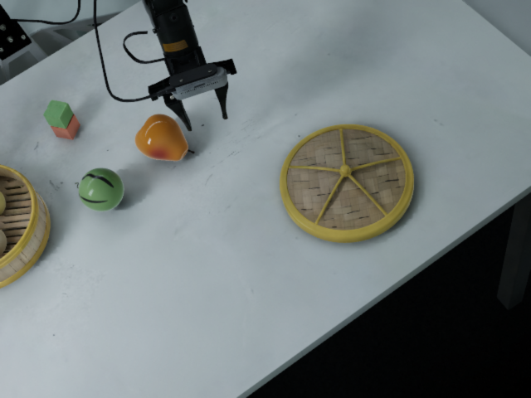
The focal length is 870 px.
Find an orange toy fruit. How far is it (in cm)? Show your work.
Position in the image: (158, 129)
Edges: (147, 118), (172, 160)
Apparent span = √((172 − 147)² + (160 − 118)²) = 49 px
True span ≈ 8.3 cm
Distance from the camera = focal length × true span ÷ apparent span = 870 × 8.3 ÷ 49 = 147.4 cm
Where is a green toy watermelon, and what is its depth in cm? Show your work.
Position in the image: (97, 183)
Edges: (81, 199), (121, 179)
Apparent span = √((121 − 81)² + (199 − 179)²) = 45 px
True span ≈ 7.4 cm
Distance from the camera = focal length × true span ÷ apparent span = 870 × 7.4 ÷ 45 = 143.1 cm
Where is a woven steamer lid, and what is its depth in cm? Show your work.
Position in the image: (372, 168)
Edges: (279, 183), (414, 183)
Apparent span = 414 − 279 = 135 px
True span ≈ 22.1 cm
Distance from the camera = focal length × true span ÷ apparent span = 870 × 22.1 ÷ 135 = 142.4 cm
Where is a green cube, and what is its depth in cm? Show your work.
Position in the image: (57, 113)
Edges: (52, 125), (64, 101)
Apparent span = √((64 − 52)² + (125 − 101)²) = 27 px
True span ≈ 5.0 cm
Distance from the camera = focal length × true span ÷ apparent span = 870 × 5.0 ÷ 27 = 161.1 cm
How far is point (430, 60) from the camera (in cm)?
156.1
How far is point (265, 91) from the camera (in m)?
1.582
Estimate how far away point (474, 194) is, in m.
1.414
